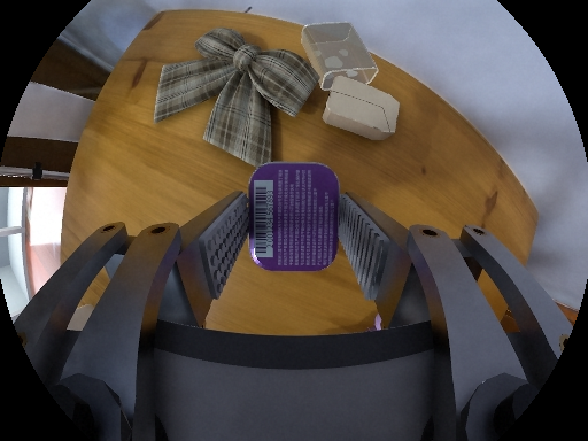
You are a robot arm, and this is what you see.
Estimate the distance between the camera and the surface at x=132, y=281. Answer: About 2.4cm
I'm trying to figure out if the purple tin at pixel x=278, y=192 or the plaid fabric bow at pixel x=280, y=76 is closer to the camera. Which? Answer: The purple tin
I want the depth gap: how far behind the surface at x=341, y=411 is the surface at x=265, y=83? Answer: About 11.0cm
